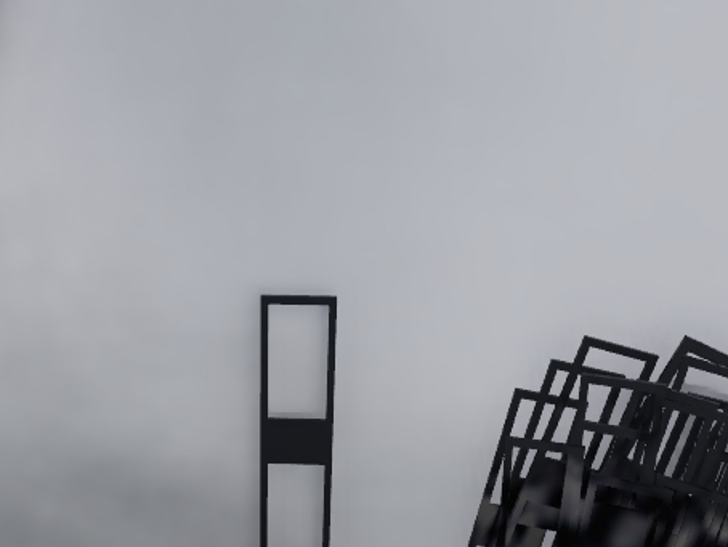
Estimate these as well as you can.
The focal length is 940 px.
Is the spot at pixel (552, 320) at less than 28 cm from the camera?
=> yes
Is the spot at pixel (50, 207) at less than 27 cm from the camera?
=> yes
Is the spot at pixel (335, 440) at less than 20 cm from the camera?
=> yes
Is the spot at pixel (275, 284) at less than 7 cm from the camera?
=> no
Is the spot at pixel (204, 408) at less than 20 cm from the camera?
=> yes
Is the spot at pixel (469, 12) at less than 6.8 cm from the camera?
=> no
